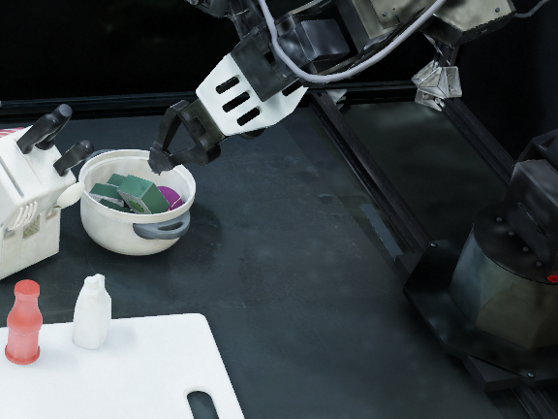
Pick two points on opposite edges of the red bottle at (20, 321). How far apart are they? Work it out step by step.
Physical size ≈ 3.0 cm
Edges: (6, 321), (42, 323)
Size in pixels = √((42 - 6)² + (323 - 321)²) = 36 px
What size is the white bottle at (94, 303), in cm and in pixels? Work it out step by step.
Physical size ≈ 6.9 cm
Edges: (88, 349), (98, 274)
Size in pixels = √((98 - 88)² + (349 - 274)²) = 76 px
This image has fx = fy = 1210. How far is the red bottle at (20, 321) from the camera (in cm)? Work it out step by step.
Distance = focal length × physical size / size in pixels = 1210 × 3.0 / 36 = 100.8 cm
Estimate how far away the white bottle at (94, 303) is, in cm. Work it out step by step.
Distance = focal length × physical size / size in pixels = 1210 × 6.9 / 76 = 109.9 cm
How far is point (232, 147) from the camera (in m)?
1.375
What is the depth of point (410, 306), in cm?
117.5
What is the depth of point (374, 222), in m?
1.285
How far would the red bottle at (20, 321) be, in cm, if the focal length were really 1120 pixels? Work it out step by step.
Distance = focal length × physical size / size in pixels = 1120 × 3.0 / 36 = 93.3 cm
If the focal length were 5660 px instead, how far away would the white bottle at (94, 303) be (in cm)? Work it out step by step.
Distance = focal length × physical size / size in pixels = 5660 × 6.9 / 76 = 513.9 cm
